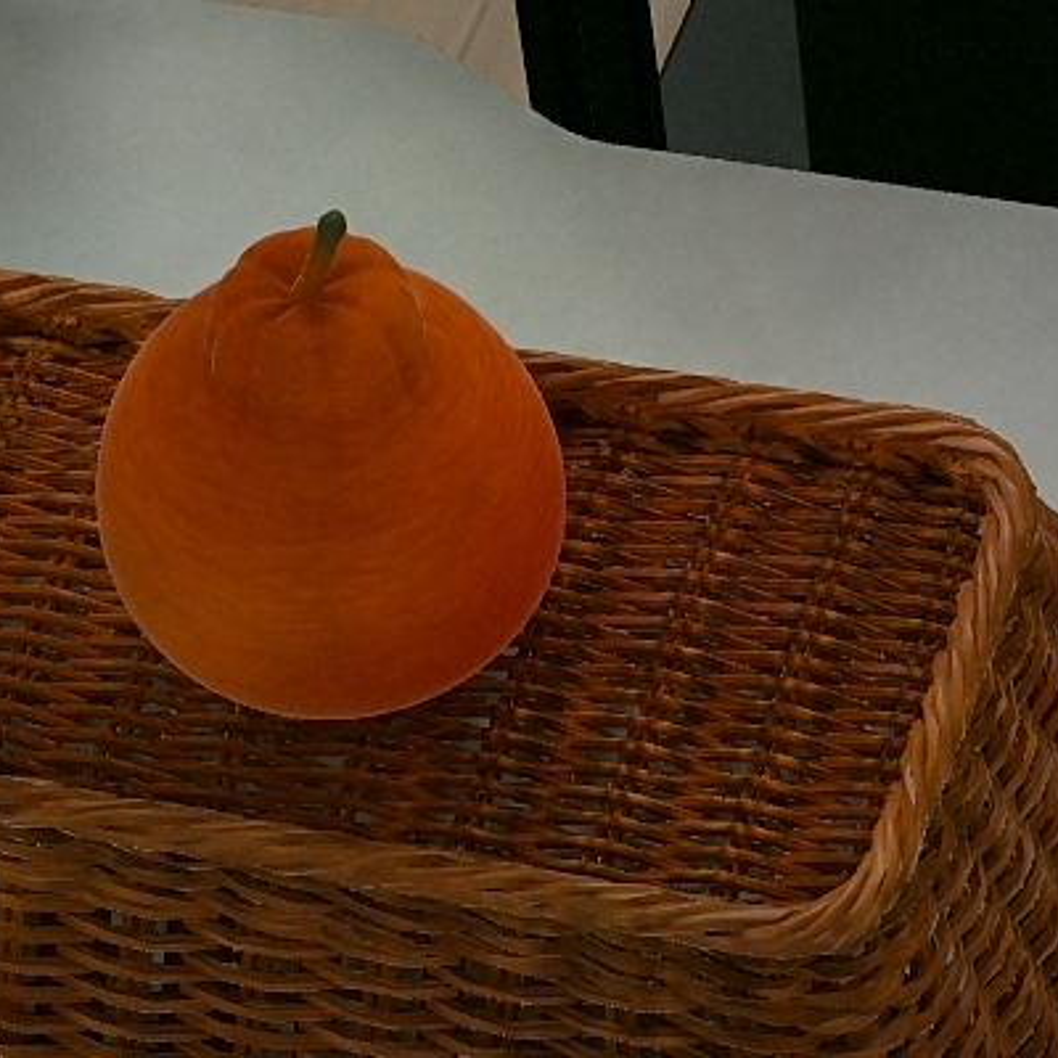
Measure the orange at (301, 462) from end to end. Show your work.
Real size ≈ 8.4 cm
Endpoints: (161, 323), (494, 655)
Apparent size = sqrt((494 - 161)^2 + (655 - 323)^2) = 470 px
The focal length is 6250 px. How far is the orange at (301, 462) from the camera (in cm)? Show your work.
Distance = focal length * real size / apparent size = 6250 * 8.4 / 470 = 111.7 cm
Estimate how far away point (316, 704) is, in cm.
111.1
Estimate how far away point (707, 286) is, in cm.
132.2
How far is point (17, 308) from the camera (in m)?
1.209
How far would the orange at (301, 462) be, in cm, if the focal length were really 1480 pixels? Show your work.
Distance = focal length * real size / apparent size = 1480 * 8.4 / 470 = 26.5 cm
